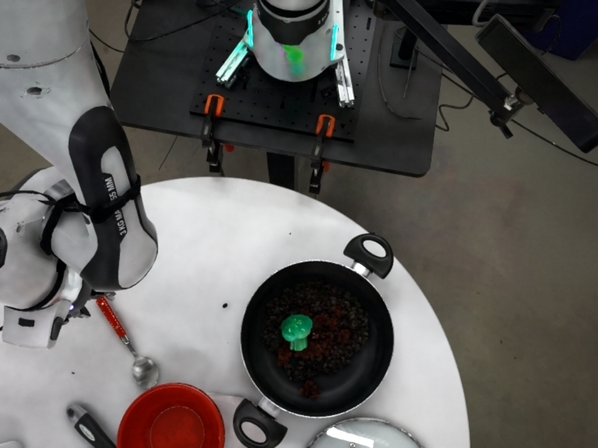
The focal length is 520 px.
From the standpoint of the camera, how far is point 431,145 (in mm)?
938

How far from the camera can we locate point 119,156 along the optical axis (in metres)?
0.503

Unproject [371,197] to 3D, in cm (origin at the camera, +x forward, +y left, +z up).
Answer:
(178.0, -24.9, 8.9)

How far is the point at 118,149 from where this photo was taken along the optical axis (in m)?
0.497

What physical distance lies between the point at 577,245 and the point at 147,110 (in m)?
1.465

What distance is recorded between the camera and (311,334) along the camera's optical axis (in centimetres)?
90.8

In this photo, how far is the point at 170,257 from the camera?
3.149ft

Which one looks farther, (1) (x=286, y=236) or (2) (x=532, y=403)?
(2) (x=532, y=403)

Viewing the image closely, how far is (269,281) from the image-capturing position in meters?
0.864

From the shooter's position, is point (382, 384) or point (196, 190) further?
point (196, 190)

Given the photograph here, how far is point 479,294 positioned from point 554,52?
3.255ft

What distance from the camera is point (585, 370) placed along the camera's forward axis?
63.41 inches

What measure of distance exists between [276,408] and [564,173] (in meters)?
1.482

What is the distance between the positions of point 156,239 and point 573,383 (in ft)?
4.860

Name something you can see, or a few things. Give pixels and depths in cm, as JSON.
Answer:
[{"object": "black pot", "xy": [271, 384], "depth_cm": 88.3}, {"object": "black serving spoon", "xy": [86, 430], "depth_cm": 84.2}, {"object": "green toy vegetable", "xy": [302, 327], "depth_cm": 86.5}]

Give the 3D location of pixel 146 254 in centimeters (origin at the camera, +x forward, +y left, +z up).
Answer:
(61.0, 17.9, -3.6)

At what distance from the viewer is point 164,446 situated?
0.838 metres

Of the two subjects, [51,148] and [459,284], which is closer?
[51,148]
